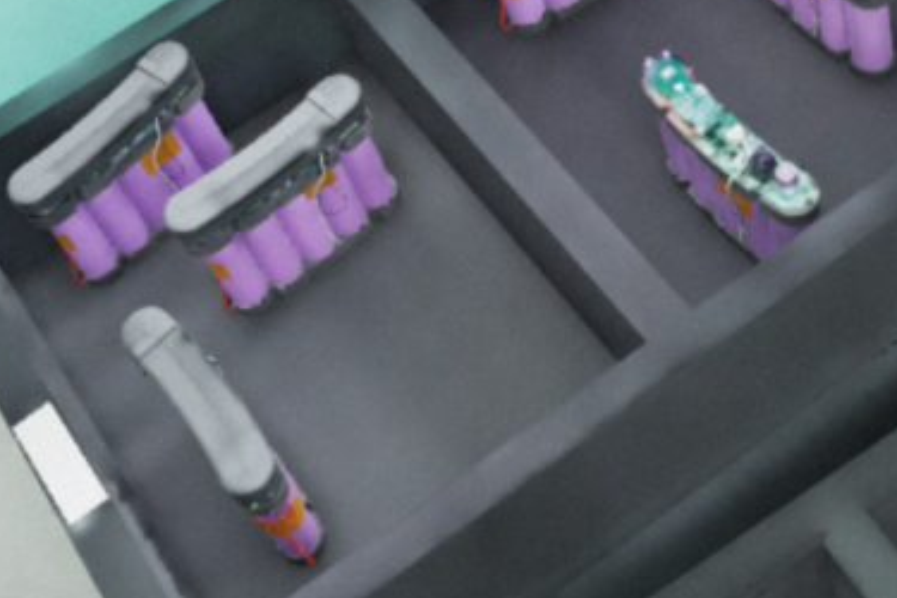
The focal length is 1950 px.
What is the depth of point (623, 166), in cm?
106.4
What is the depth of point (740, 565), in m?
0.933
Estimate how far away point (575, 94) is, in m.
1.101
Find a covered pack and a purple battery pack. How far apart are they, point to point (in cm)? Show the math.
Covered pack: pixel (173, 159), depth ~ 107.9 cm
Purple battery pack: pixel (300, 546), depth ~ 95.3 cm
Gap across the image ~ 19.9 cm
Depth gap = 107.9 - 95.3 = 12.6 cm
Distance = sqrt(gap across the image**2 + depth gap**2) = sqrt(19.9**2 + 12.6**2) = 23.6 cm
